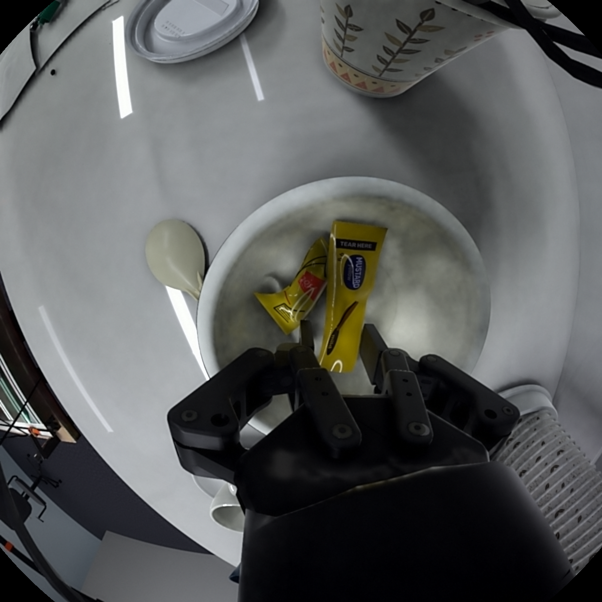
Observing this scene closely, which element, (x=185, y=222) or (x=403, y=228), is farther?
(x=185, y=222)

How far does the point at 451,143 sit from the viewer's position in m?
0.136

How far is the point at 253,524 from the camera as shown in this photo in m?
0.044

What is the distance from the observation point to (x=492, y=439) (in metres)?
0.075

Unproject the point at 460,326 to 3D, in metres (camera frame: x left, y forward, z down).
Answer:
(-0.093, 0.136, 0.015)

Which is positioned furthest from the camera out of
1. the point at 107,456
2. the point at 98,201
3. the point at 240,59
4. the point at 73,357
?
the point at 107,456

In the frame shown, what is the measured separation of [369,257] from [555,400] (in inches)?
12.84

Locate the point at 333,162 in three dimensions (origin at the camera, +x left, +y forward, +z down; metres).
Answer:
(-0.019, 0.144, -0.082)

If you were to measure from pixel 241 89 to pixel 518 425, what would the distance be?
1.159ft

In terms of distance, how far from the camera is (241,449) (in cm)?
7.4

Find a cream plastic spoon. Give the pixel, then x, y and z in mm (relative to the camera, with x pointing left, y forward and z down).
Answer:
[166, 261], at (84, 152, -25)

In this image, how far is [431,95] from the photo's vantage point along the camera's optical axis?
125 mm

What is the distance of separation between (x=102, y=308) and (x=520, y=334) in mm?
358

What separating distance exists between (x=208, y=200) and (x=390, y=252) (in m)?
0.118

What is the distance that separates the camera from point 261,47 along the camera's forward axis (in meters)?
0.115

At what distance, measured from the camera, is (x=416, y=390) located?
89mm

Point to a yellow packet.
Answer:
(360, 265)

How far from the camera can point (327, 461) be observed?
6.5cm
